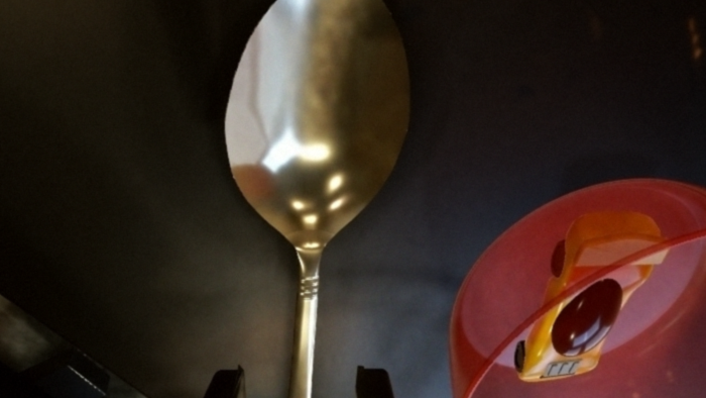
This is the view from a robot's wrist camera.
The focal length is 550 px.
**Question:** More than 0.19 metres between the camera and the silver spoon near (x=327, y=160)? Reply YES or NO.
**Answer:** NO

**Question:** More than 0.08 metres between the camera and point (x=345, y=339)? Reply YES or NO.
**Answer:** YES

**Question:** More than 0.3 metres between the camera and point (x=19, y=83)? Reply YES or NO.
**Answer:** NO

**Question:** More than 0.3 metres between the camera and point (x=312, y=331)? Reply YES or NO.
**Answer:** NO

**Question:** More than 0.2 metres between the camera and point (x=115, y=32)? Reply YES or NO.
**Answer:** NO

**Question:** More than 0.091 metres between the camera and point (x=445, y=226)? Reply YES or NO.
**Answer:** YES

